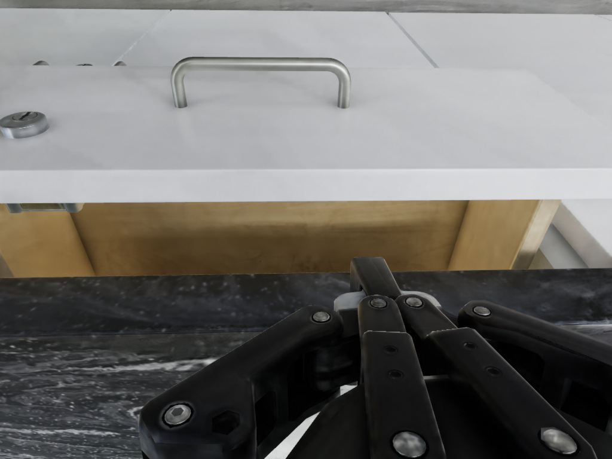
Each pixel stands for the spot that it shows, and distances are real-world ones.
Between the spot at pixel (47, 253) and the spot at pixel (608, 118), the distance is 52 centimetres.
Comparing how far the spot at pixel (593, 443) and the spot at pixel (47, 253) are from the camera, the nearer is the spot at pixel (593, 443).
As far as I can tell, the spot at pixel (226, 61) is 24 centimetres from the camera.
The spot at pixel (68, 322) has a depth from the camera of 20 centimetres.
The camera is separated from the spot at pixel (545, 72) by 53 centimetres.
